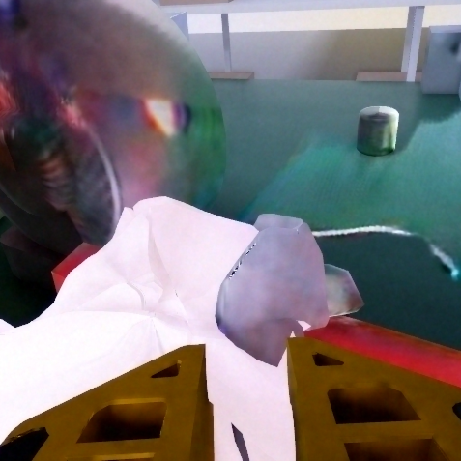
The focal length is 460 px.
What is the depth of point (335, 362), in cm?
7.7
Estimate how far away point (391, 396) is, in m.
0.067
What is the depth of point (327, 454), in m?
0.052
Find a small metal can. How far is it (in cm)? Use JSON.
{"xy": [382, 125], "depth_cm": 61.5}
